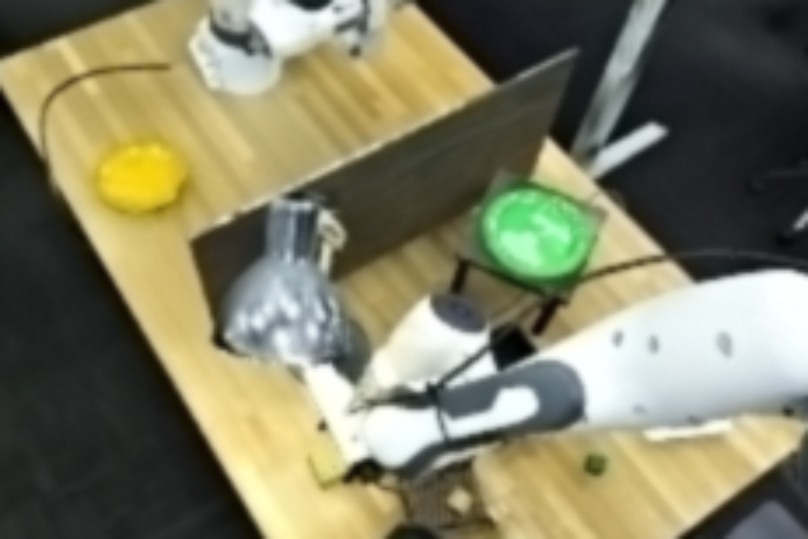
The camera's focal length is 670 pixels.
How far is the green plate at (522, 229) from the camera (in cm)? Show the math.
True span ~ 17.6 cm
Edge pixels: (483, 232), (590, 232)
Span in pixels = 590 - 483 = 107 px
Distance = focal length * true span / span in pixels = 670 * 17.6 / 107 = 110.2 cm
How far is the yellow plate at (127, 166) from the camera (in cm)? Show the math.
True span ~ 17.5 cm
Edge pixels: (94, 176), (184, 176)
Span in pixels = 184 - 94 = 90 px
Distance = focal length * true span / span in pixels = 670 * 17.5 / 90 = 130.3 cm
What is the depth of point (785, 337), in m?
0.45
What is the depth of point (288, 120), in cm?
140.1
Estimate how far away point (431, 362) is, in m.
0.75
